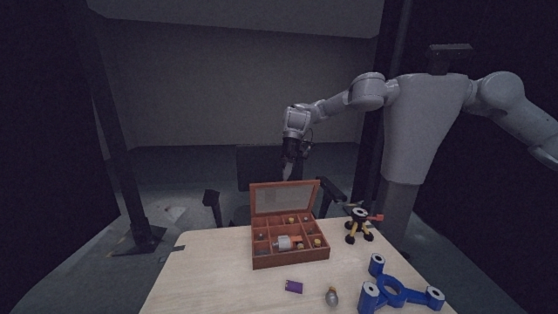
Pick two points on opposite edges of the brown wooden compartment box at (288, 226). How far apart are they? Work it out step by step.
Real size ≈ 26.8 cm
Opposite edges: (286, 181), (291, 264)
Apparent size = √((291 − 286)² + (264 − 181)²) = 83 px
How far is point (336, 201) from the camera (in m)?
0.826
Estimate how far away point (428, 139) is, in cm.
63.9
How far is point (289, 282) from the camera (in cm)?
49.7
